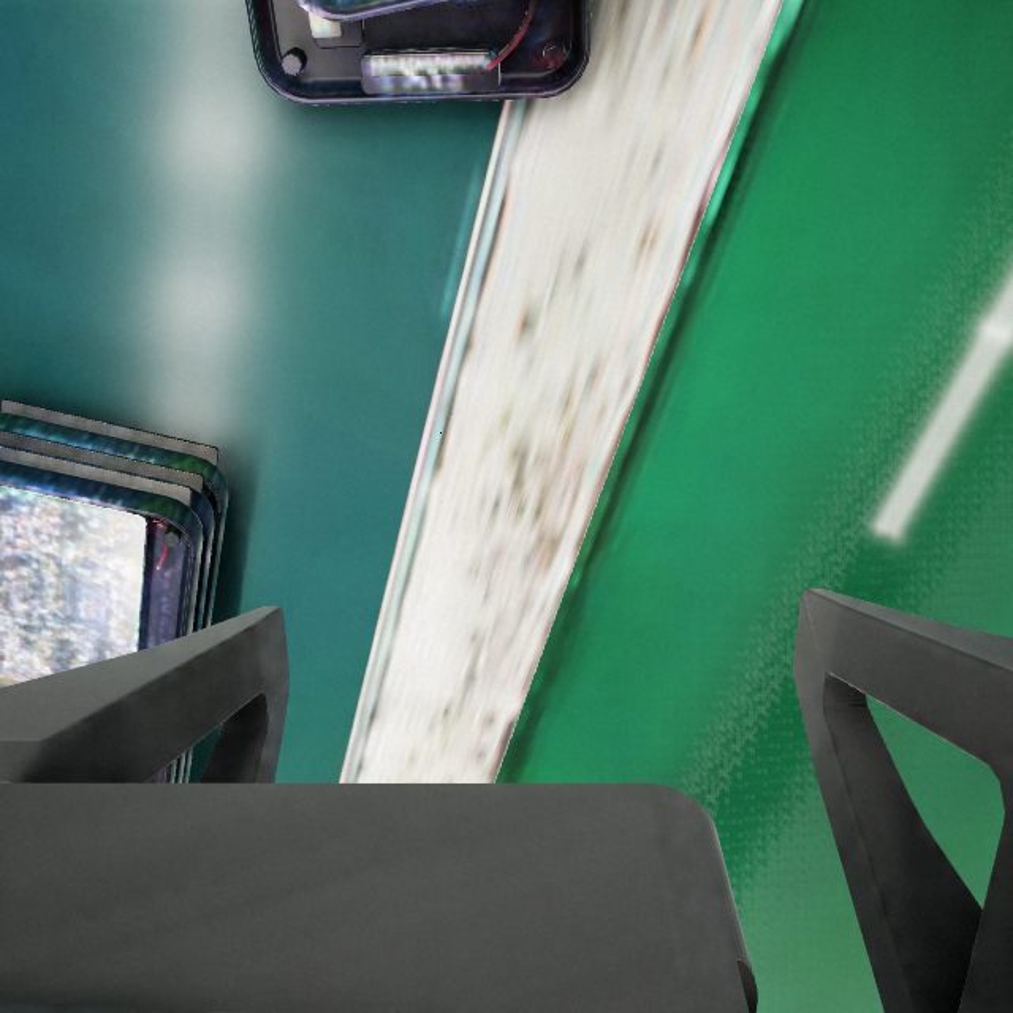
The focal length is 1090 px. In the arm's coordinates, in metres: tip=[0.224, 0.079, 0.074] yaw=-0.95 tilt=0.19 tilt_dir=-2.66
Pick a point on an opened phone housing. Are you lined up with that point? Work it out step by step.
Opened phone housing: pixel (89, 428)
Spot straight below the gripper: (540, 388)
Error right in the image: about -0.096 m
Error up in the image: about -0.010 m
Image right, in the arm's axes = (cos(yaw), sin(yaw)) = (cos(-0.95), sin(-0.95)) = (0.582, -0.813)
Image up, in the arm's axes = (-sin(yaw), cos(yaw)) = (0.813, 0.582)
Move = error right * image right + error up * image up = -0.096 * (0.582, -0.813) + (-0.010) * (0.813, 0.582) = (-0.064, 0.072) m
Target = tip + move = (0.224, 0.079) + (-0.064, 0.072) = (0.160, 0.151) m
Length of the move = sqrt((-0.064)^2 + 0.072^2) = 0.096 m
Lined up (within 0.02 m)? 0.096 >= 0.02, so no
